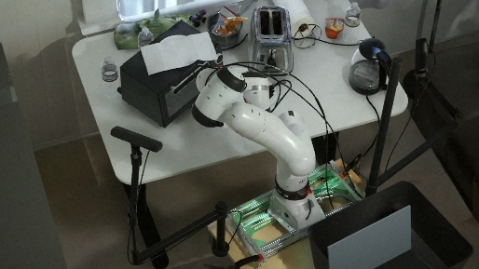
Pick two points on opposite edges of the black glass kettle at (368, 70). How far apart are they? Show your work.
Physical size: about 22.8 cm
Edges: (364, 93), (376, 38)
Apparent size = sqrt((376 - 364)^2 + (93 - 38)^2) = 56 px
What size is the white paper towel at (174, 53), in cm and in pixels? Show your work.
Physical size: about 27.4 cm
Edges: (144, 60), (213, 44)
Apparent size = sqrt((213 - 144)^2 + (60 - 44)^2) = 71 px
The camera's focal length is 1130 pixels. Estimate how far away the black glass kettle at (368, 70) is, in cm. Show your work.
Depth = focal length * physical size / apparent size = 1130 * 22.8 / 56 = 460.1 cm
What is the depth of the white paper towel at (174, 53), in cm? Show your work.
Depth = focal length * physical size / apparent size = 1130 * 27.4 / 71 = 436.1 cm
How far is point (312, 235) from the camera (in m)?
3.88
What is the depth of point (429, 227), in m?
3.96
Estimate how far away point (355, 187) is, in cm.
414.4
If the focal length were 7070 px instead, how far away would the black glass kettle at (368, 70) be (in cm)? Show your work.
Depth = focal length * physical size / apparent size = 7070 * 22.8 / 56 = 2878.5 cm
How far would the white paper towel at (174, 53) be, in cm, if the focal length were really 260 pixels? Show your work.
Depth = focal length * physical size / apparent size = 260 * 27.4 / 71 = 100.3 cm
